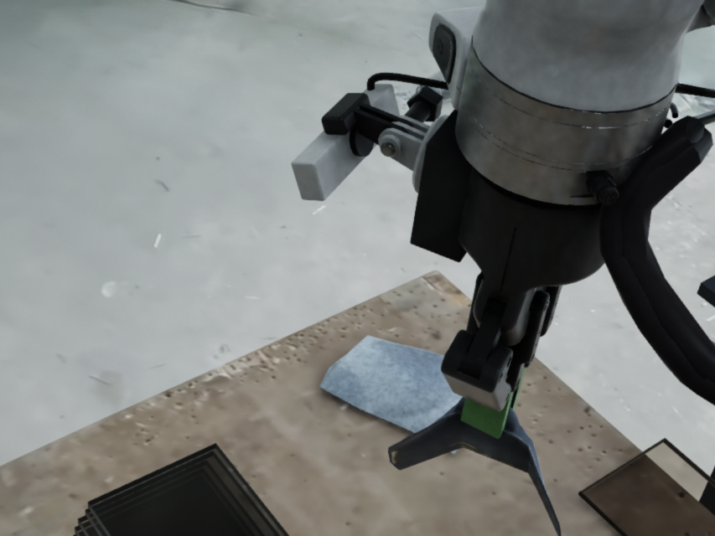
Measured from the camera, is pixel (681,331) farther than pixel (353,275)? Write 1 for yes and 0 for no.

0

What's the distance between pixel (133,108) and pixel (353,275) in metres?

0.61 meters

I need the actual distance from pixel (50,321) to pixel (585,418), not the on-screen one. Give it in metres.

1.29 meters

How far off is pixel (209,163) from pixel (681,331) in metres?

1.90 meters

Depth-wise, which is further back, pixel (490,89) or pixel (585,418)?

pixel (585,418)

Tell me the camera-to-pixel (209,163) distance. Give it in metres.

2.39 meters

